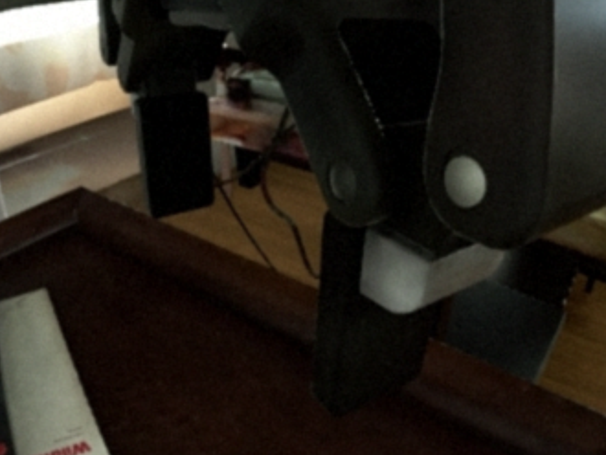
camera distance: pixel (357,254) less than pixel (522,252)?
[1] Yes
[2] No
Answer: 1
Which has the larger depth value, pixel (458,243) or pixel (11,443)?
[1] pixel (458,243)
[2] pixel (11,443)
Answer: 2
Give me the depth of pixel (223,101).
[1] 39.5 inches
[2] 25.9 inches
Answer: 2
